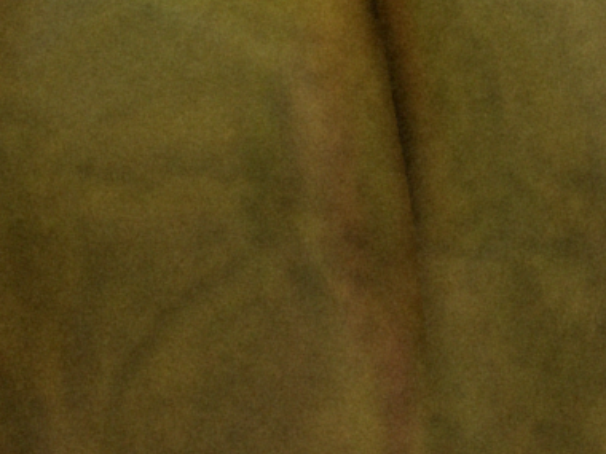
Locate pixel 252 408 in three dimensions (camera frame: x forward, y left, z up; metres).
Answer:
(0.086, 0.003, -0.012)

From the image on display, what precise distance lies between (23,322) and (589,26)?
0.039 metres

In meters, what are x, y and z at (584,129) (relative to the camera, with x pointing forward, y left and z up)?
(0.073, -0.016, 0.006)

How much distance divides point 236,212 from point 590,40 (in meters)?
0.022

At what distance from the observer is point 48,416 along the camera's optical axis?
8.6 centimetres

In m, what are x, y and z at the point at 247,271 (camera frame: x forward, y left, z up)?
(0.077, 0.003, -0.003)

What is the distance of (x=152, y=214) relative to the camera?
75 mm

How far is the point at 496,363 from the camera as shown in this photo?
85mm

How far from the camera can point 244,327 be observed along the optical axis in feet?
0.263

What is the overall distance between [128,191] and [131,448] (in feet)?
0.069

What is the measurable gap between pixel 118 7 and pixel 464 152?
22 mm

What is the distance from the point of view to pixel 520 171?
0.245 feet

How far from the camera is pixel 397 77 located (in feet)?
0.257

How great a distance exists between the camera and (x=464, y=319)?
84 millimetres

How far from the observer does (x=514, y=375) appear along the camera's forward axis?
8.5cm

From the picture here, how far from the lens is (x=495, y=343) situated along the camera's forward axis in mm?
84
